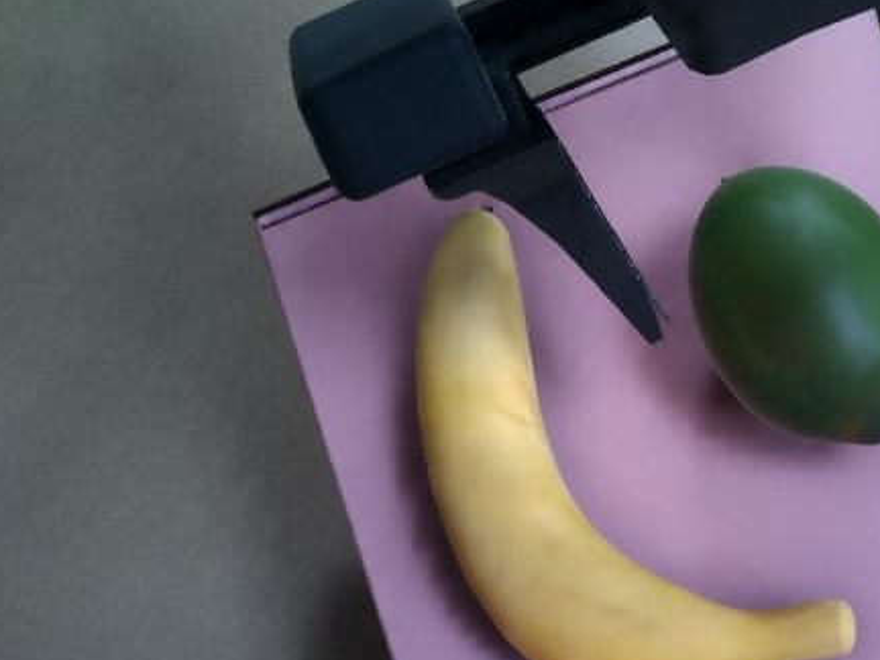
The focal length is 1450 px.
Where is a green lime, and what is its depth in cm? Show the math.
Position in the image: (819, 273)
Edges: (808, 169), (808, 440)
Apparent span = 440 - 169 = 271 px
True span ≈ 7.0 cm
Distance from the camera = focal length * true span / apparent span = 1450 * 7.0 / 271 = 37.5 cm
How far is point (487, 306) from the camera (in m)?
0.39
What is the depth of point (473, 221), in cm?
41.1
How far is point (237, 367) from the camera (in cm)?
55.9
